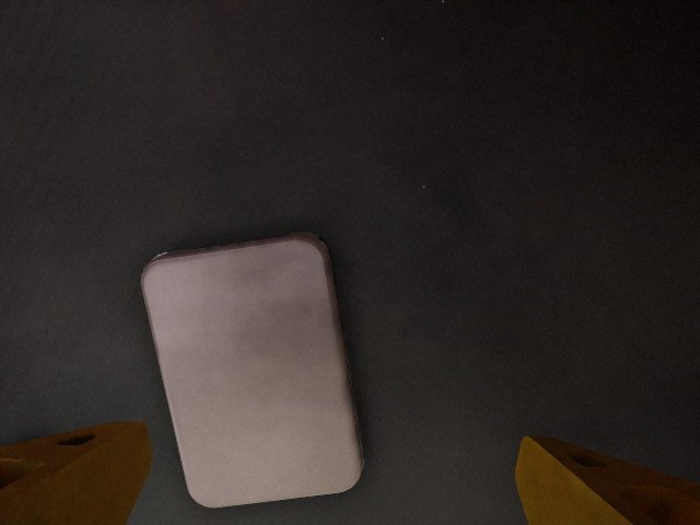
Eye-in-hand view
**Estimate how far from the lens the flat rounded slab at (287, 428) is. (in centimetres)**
roughly 12.2 cm

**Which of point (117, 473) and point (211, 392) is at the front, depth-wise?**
point (117, 473)

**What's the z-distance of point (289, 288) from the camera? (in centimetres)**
roughly 11.5 cm

